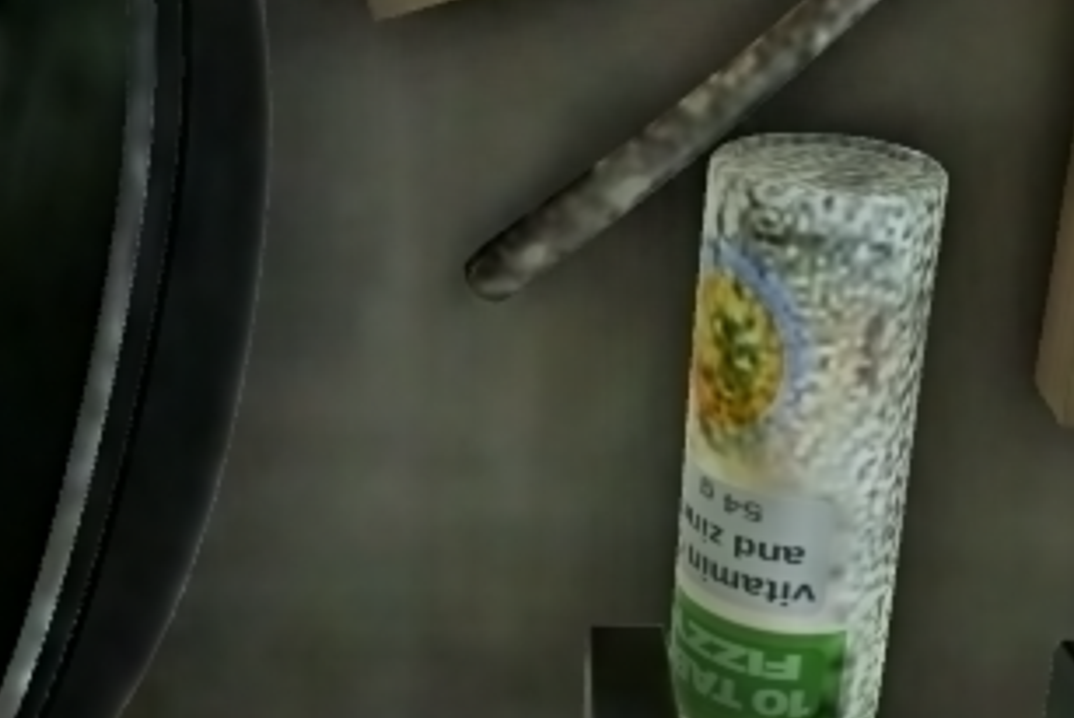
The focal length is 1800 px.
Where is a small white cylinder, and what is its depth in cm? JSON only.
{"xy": [785, 495], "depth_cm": 21.9}
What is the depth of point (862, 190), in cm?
20.8
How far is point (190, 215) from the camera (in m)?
0.181
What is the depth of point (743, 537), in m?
0.224
